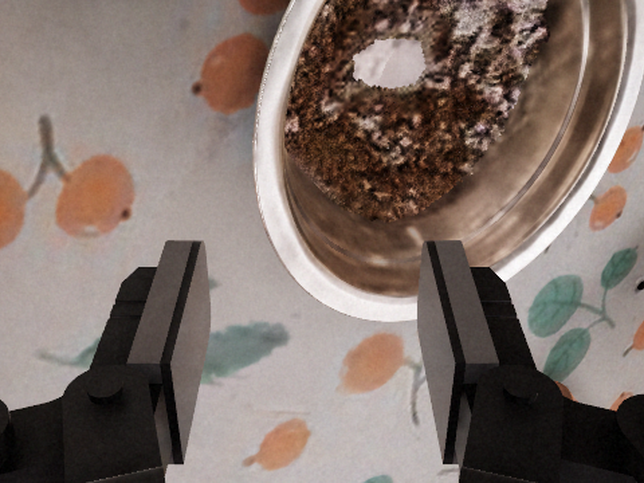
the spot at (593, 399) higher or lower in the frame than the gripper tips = lower
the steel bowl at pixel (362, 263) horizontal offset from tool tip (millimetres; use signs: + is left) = -14
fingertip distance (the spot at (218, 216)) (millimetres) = 102
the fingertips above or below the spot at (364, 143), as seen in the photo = below
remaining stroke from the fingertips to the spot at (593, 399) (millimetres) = 192
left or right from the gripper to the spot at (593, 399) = right
